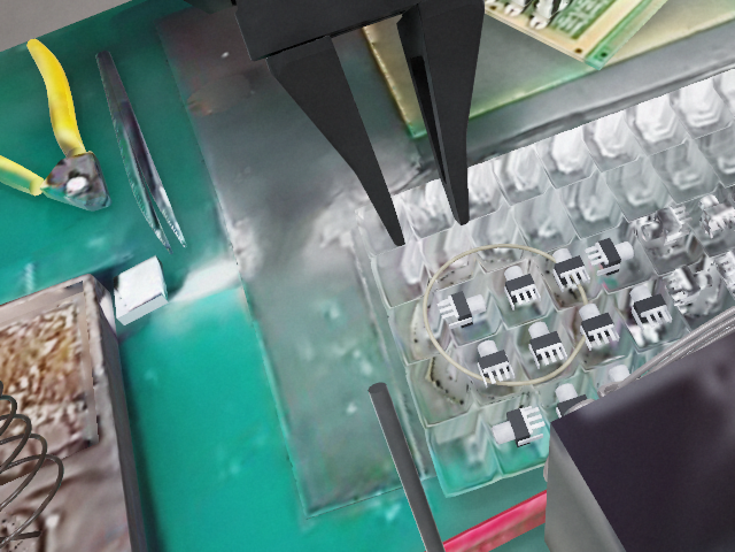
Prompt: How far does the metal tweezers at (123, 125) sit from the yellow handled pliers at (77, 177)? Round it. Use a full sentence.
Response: In the real scene, the yellow handled pliers at (77, 177) and the metal tweezers at (123, 125) are separated by 3 cm, point to point.

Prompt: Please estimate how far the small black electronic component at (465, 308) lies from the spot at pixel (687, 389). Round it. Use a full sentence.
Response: The distance separating the small black electronic component at (465, 308) and the spot at pixel (687, 389) is roughly 14 cm.

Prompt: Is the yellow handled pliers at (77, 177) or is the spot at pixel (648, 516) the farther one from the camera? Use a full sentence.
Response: Comparing how far the yellow handled pliers at (77, 177) and the spot at pixel (648, 516) are from the camera, the farther is the yellow handled pliers at (77, 177).

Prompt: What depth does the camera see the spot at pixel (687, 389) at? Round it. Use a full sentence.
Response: The camera sees the spot at pixel (687, 389) at a depth of 15 cm.

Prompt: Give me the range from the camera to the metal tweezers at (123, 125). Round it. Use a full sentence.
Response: Seen from the camera, the metal tweezers at (123, 125) lie at a depth of 37 cm.

